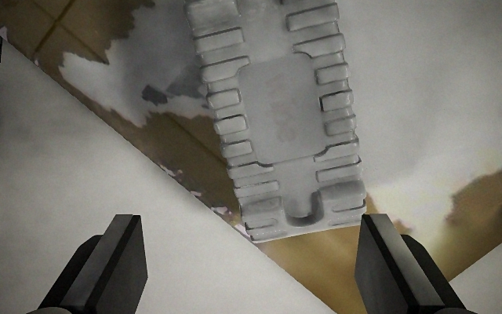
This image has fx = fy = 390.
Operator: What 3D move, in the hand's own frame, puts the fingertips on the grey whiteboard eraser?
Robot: To get to the grey whiteboard eraser: 11 millimetres right, 25 millimetres up and 42 millimetres forward.
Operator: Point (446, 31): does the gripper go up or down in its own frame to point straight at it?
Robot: In the gripper frame, the vertical direction toward point (446, 31) is up.
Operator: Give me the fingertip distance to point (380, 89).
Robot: 119 millimetres from the fingertips.
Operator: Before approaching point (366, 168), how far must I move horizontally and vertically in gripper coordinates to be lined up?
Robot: The in-plane displacement from the gripper axis to point (366, 168) amounts to 64 millimetres right and 15 millimetres down.
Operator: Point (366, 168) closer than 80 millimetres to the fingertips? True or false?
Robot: False
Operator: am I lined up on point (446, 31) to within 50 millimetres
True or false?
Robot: False
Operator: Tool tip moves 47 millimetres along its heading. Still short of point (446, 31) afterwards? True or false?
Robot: True
